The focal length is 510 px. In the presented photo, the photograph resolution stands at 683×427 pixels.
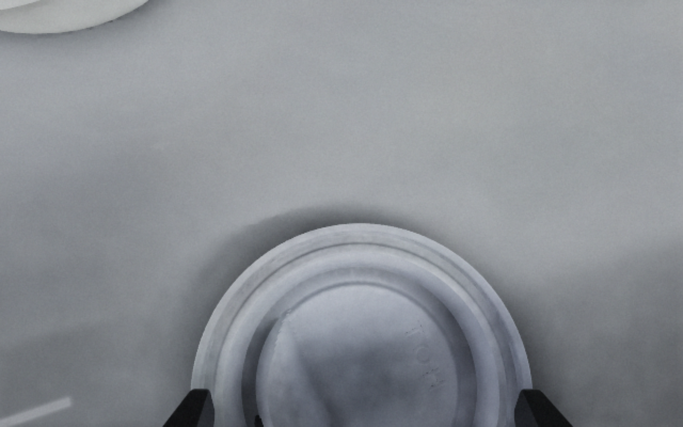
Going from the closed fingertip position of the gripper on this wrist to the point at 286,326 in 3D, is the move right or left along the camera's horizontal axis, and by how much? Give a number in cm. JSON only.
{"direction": "left", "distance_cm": 2.2}

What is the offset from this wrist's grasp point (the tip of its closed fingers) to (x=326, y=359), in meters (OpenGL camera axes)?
(-0.010, 0.000, -0.035)

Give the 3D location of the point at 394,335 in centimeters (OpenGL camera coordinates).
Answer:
(1.6, -3.7, -15.6)

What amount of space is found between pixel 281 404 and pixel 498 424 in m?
0.06

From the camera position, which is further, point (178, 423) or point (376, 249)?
point (376, 249)

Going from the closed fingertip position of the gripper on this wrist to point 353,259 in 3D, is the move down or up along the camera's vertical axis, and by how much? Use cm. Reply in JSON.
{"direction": "up", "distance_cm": 3.0}

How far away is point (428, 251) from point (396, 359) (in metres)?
0.03

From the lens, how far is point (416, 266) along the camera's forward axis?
14.9 centimetres

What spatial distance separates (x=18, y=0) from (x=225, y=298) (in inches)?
3.53

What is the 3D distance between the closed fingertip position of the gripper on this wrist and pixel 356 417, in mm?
36

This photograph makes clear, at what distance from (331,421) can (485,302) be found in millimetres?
57

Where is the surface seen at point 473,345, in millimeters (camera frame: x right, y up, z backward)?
(40, -40, -154)

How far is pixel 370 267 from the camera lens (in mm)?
162

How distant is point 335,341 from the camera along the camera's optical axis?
15.6 centimetres

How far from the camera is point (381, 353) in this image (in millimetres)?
155

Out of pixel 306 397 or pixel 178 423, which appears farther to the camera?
pixel 306 397

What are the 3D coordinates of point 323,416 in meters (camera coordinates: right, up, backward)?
(-0.005, -0.059, -0.150)

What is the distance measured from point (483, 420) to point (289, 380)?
57 mm

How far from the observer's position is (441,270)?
0.485 feet

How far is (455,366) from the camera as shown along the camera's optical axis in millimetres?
154

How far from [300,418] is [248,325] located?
30mm

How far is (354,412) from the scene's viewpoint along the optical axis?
15.1 cm

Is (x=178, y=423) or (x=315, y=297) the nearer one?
(x=178, y=423)

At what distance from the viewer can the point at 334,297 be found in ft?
0.52

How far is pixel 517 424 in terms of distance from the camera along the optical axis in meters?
0.12
